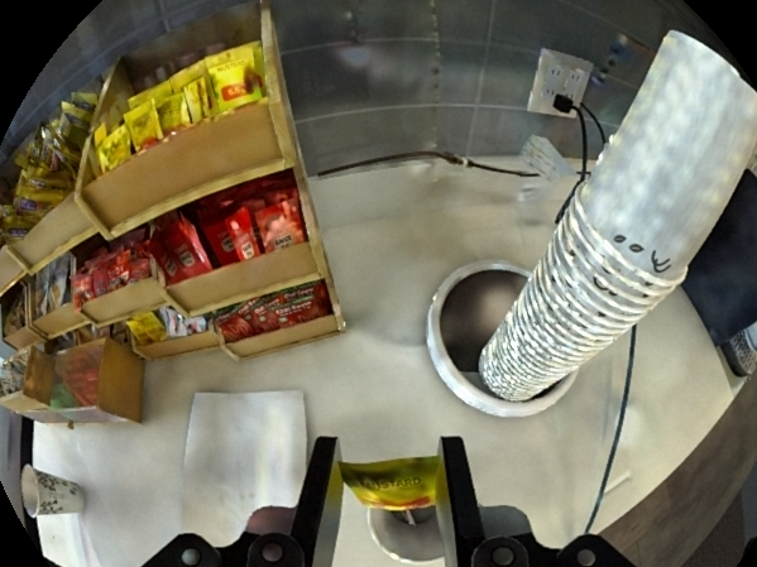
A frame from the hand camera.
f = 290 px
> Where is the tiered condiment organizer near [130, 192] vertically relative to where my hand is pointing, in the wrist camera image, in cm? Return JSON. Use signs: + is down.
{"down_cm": -10.9}
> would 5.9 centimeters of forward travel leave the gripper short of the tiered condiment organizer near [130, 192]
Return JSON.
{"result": true}
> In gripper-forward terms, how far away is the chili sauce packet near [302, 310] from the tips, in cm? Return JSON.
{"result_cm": 26.1}
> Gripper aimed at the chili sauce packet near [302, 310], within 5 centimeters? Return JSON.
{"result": false}
